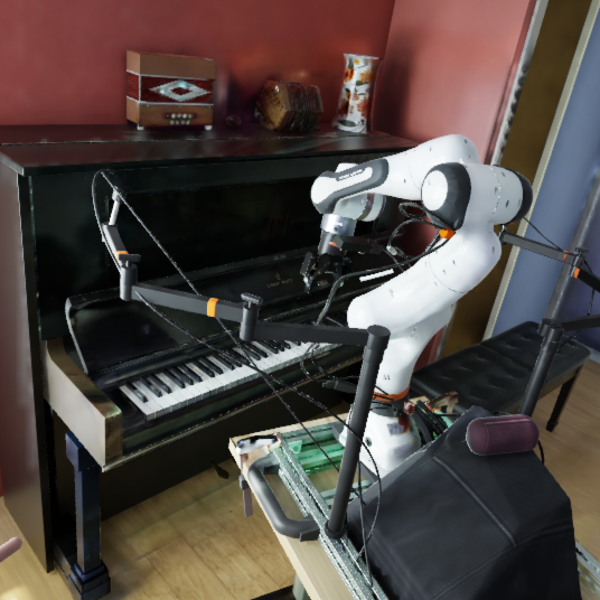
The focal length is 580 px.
> Please report the distance between the lens and the piano located at (91, 437).
About 4.6 feet.
> how far is the piano located at (91, 437) from the maroon pouch located at (480, 434) in real life
About 3.0 feet.
> What is the Euclidean distance between the button accordion located at (169, 100) and the white floral vase located at (348, 119)?
About 2.5 feet.
> Tell me how far into the scene the brown concertina located at (283, 104) sits, measured from the camera.
About 6.5 feet.
> From the camera's point of view, which is nearer: the button accordion located at (169, 100) or the point at (345, 523)?
The point at (345, 523).
> Hey, which is nearer the camera, the maroon pouch located at (480, 434) or the white floral vase located at (348, 119)?
The maroon pouch.
> What distance separates the point at (596, 3) from the camera?
About 7.9 feet.
> What's the camera depth reading for the point at (294, 238)?
About 6.6 feet.
